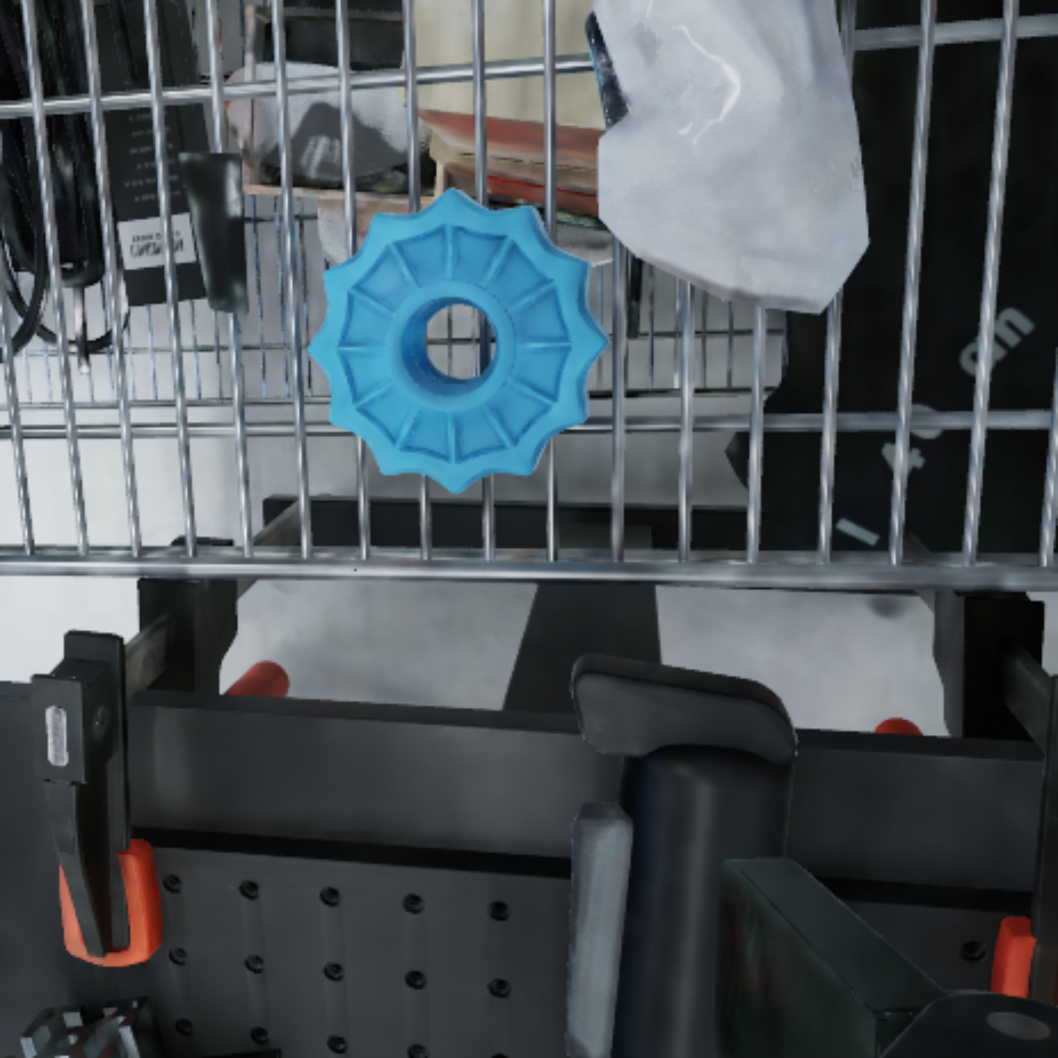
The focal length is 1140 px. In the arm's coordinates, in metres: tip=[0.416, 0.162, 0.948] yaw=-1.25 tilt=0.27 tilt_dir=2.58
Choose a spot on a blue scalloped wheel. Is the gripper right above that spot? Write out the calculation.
Blue scalloped wheel: pixel (423, 263)
Where the gripper would land: (587, 360)
Offset right in the picture ≈ -0.022 m
Offset up in the picture ≈ 0.077 m
Picture right, in the arm's axes = (cos(yaw), sin(yaw)) = (cos(-1.25), sin(-1.25)) = (0.315, -0.949)
Picture up, in the arm's axes = (-sin(yaw), cos(yaw)) = (0.949, 0.315)
Move = offset right × picture right + offset up × picture up = -0.022 × (0.315, -0.949) + 0.077 × (0.949, 0.315) = (0.066, 0.045) m
Goal = tip + move = (0.416, 0.162) + (0.066, 0.045) = (0.482, 0.207) m
Length of the move = √(0.066² + 0.045²) = 0.080 m
Lined up (within 0.02 m)? 0.080 ≥ 0.02, so no
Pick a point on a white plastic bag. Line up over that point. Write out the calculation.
White plastic bag: pixel (778, 140)
Where the gripper would land: (587, 360)
Offset right in the picture ≈ 0.067 m
Offset up in the picture ≈ 0.105 m
Picture right, in the arm's axes = (cos(yaw), sin(yaw)) = (cos(-1.25), sin(-1.25)) = (0.315, -0.949)
Picture up, in the arm's axes = (-sin(yaw), cos(yaw)) = (0.949, 0.315)
Move = offset right × picture right + offset up × picture up = 0.067 × (0.315, -0.949) + 0.105 × (0.949, 0.315) = (0.121, -0.031) m
Goal = tip + move = (0.416, 0.162) + (0.121, -0.031) = (0.537, 0.131) m
Length of the move = √(0.121² + (-0.031)²) = 0.125 m
Lined up already (within 0.02 m)? 0.125 ≥ 0.02, so no
